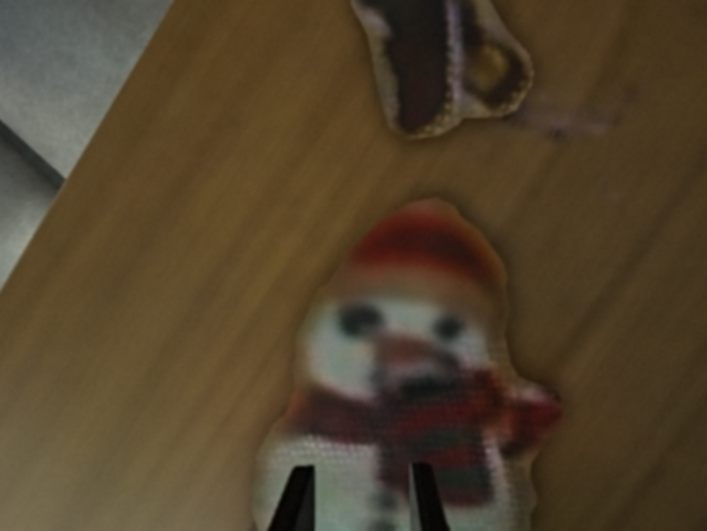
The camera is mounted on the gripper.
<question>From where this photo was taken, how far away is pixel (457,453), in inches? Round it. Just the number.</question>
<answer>5</answer>
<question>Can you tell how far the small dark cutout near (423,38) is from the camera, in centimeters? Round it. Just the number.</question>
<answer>12</answer>
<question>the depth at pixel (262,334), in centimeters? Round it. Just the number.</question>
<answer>13</answer>
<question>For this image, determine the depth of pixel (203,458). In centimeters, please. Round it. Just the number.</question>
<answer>13</answer>
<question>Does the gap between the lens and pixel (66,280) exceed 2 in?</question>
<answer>yes</answer>
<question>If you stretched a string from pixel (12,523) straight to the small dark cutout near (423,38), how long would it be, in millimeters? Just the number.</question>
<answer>234</answer>
